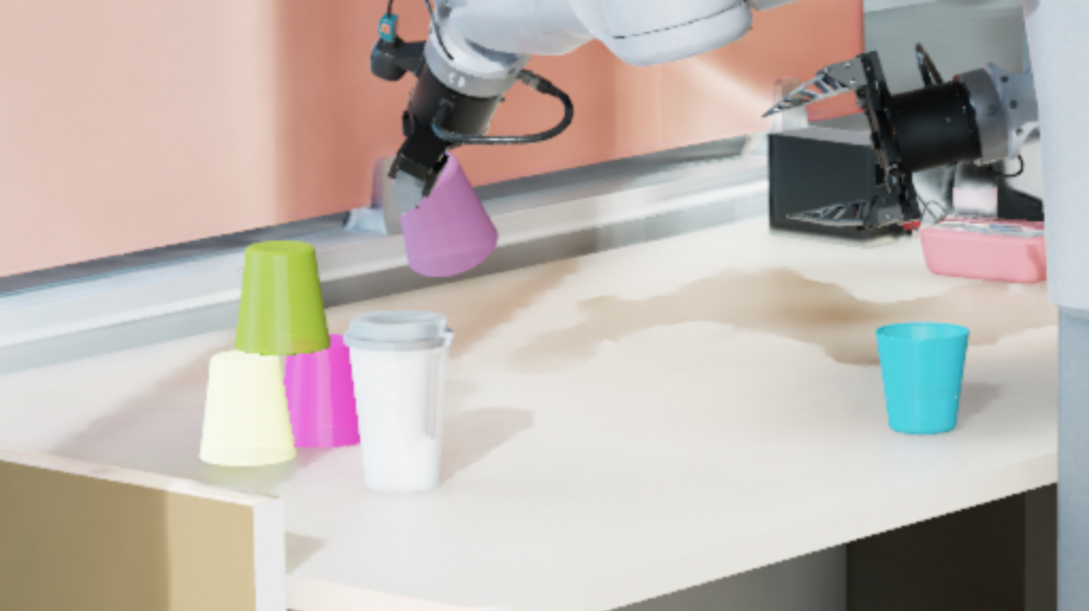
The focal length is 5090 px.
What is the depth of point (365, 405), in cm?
391.2
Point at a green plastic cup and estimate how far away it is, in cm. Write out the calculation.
Position in the image: (290, 301)
Endpoints: (282, 241), (282, 355)
Size in the image = 355 - 241 = 114 px
True size ≈ 9.6 cm
Depth = focal length * true size / size in the image = 5090 * 9.6 / 114 = 428.6 cm
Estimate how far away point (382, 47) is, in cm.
399.9
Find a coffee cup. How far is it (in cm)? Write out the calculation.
Position in the image: (412, 409)
Endpoints: (398, 310), (398, 491)
Size in the image = 491 - 310 = 181 px
True size ≈ 14.0 cm
Depth = focal length * true size / size in the image = 5090 * 14.0 / 181 = 393.7 cm
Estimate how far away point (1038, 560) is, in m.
5.002
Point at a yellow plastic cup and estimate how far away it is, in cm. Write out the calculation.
Position in the image: (250, 409)
Endpoints: (248, 353), (248, 466)
Size in the image = 466 - 353 = 113 px
True size ≈ 9.0 cm
Depth = focal length * true size / size in the image = 5090 * 9.0 / 113 = 405.4 cm
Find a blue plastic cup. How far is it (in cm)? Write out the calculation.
Position in the image: (928, 386)
Endpoints: (882, 377), (962, 377)
Size in the image = 962 - 882 = 80 px
True size ≈ 6.5 cm
Depth = focal length * true size / size in the image = 5090 * 6.5 / 80 = 413.6 cm
